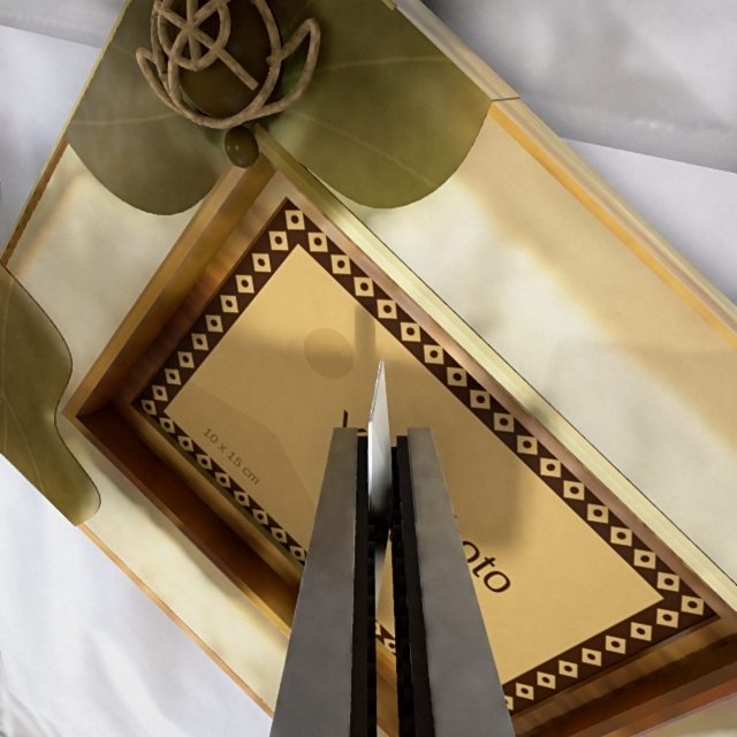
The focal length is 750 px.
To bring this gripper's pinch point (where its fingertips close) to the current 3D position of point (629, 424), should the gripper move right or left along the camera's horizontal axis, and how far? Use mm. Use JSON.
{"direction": "right", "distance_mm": 48}

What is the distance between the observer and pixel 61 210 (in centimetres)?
17.9

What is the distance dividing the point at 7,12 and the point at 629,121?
15.9cm

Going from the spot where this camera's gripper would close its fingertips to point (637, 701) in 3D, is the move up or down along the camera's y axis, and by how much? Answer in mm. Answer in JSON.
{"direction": "down", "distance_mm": 54}

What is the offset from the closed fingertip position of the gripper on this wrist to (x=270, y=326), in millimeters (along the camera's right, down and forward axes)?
(-26, -32, 39)

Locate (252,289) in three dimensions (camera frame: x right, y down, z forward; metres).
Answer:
(-0.028, -0.019, 0.178)

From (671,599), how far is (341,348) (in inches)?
3.66

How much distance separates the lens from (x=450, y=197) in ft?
0.46

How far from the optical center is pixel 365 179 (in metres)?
0.15

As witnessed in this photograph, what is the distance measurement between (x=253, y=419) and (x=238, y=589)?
48 mm

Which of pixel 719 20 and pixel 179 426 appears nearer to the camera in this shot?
pixel 719 20

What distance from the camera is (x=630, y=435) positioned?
145 mm

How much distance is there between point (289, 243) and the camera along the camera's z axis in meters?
0.17

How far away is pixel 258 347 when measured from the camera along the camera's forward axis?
0.604 feet

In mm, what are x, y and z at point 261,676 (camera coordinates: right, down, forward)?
(-31, 88, 215)

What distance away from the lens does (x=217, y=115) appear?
14.8 centimetres

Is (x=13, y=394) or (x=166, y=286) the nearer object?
(x=166, y=286)

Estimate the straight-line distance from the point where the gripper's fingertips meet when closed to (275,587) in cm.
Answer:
7.8

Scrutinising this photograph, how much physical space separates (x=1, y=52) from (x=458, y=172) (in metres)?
0.14

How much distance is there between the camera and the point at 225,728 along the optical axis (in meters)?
0.28

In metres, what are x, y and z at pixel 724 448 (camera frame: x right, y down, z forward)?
(0.066, 0.015, 0.139)

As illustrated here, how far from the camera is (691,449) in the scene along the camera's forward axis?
5.56 inches

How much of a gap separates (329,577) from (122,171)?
109 millimetres

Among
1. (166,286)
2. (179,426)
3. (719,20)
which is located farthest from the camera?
(179,426)

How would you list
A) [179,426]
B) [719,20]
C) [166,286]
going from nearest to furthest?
[719,20] < [166,286] < [179,426]

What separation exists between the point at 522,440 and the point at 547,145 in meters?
0.06

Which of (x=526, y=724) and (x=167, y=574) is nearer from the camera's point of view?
(x=526, y=724)
